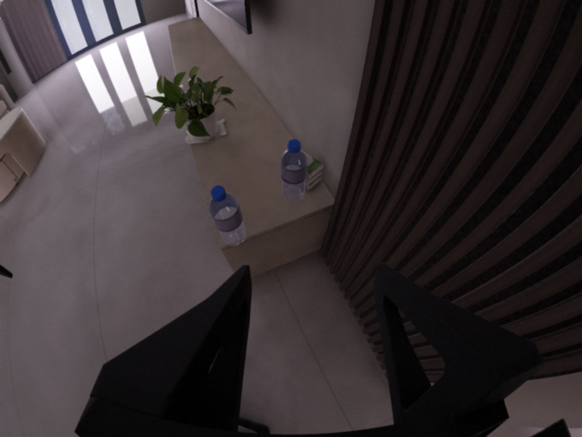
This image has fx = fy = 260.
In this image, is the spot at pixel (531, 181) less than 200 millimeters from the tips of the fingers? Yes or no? no
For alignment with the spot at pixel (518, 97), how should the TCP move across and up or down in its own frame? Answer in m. Move 0.203 meters to the right and 0.097 meters up.
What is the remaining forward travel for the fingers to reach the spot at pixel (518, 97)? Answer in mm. About 108 millimeters, forward only.
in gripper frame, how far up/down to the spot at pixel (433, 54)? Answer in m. The up/down offset of the spot at pixel (433, 54) from the tool axis, in the end effector's frame, is 0.129 meters up.
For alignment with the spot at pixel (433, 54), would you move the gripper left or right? That's right.
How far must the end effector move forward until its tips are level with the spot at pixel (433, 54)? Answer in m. Around 0.207 meters forward.
